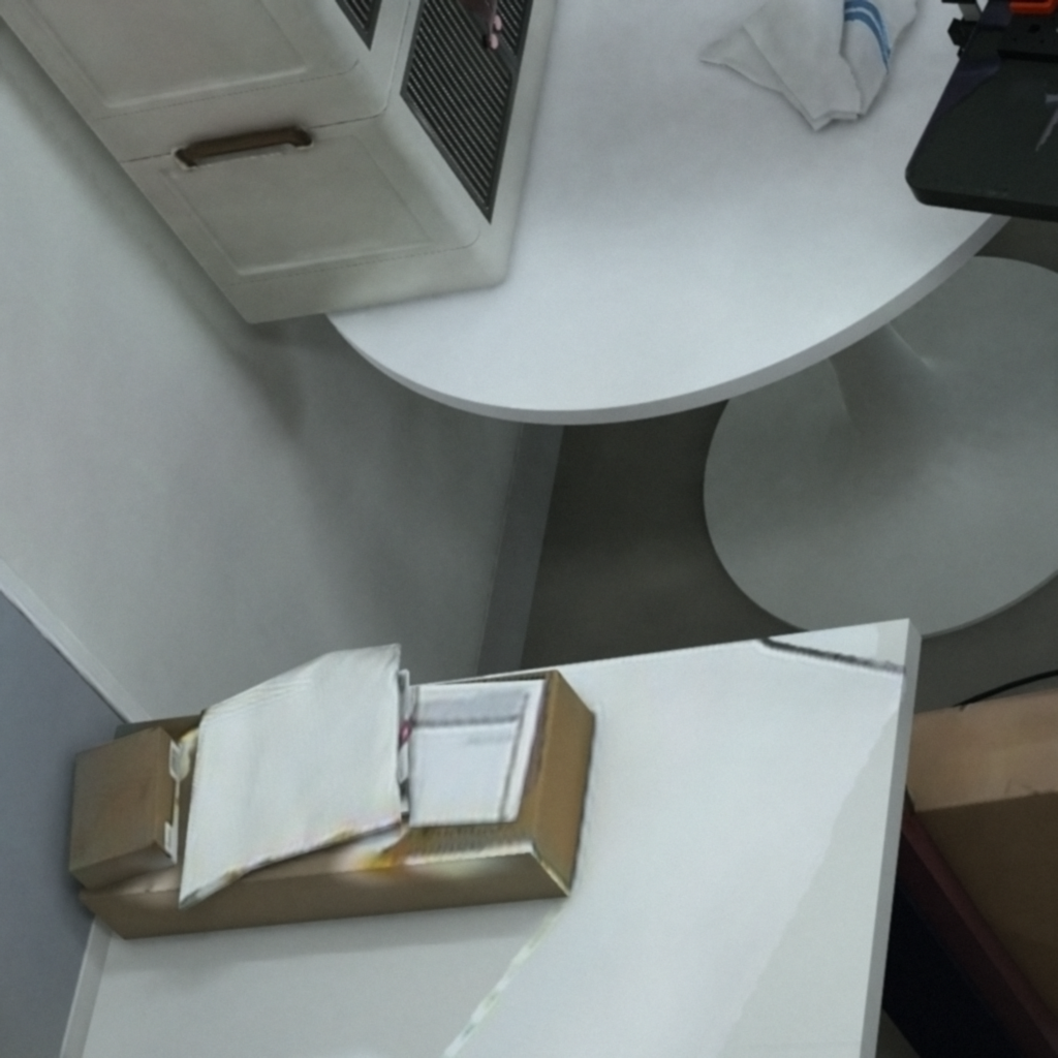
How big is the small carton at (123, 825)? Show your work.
Physical size ≈ 13.3 cm
Edges: (122, 881), (127, 735)
Size in the image = sqrt((127 - 122)^2 + (881 - 735)^2) = 146 px
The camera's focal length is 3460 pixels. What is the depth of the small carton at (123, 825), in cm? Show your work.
Depth = focal length * physical size / size in the image = 3460 * 13.3 / 146 = 315.2 cm
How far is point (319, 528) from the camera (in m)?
3.72
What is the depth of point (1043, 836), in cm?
322.7
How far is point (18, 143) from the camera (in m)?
3.26
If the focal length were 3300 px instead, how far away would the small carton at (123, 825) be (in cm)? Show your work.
Depth = focal length * physical size / size in the image = 3300 * 13.3 / 146 = 300.6 cm
